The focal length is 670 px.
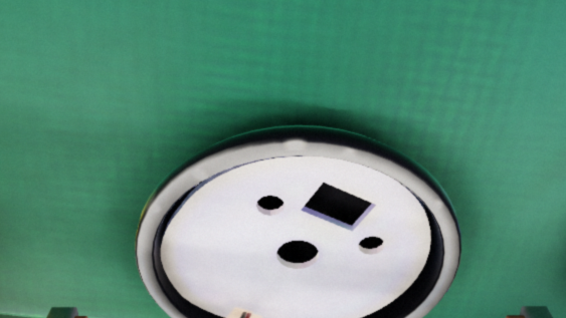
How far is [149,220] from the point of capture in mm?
130

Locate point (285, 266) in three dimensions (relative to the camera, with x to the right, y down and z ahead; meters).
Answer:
(0.000, 0.023, 0.144)

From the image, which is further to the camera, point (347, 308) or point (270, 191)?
point (347, 308)

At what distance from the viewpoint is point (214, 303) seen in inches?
5.97

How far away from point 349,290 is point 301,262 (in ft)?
0.040

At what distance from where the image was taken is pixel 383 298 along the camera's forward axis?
151 mm

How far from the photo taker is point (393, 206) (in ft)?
0.433

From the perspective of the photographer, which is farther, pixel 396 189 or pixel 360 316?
pixel 360 316

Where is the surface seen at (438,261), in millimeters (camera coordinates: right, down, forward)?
(33, 21, 141)

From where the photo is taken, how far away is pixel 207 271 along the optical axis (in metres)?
0.145

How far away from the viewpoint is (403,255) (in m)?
0.141

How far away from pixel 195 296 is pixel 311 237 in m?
0.032

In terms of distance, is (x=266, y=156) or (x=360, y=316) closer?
(x=266, y=156)

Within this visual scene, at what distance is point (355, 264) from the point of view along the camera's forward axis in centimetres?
14.3

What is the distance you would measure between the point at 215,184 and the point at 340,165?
0.95 inches

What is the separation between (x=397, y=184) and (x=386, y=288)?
0.031m

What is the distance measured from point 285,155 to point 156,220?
0.030 m

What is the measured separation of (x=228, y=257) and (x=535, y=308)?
0.061m

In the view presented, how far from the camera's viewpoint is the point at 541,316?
11.8 centimetres

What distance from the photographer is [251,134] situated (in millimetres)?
120

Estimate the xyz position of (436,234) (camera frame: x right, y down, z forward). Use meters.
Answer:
(0.032, 0.016, 0.140)
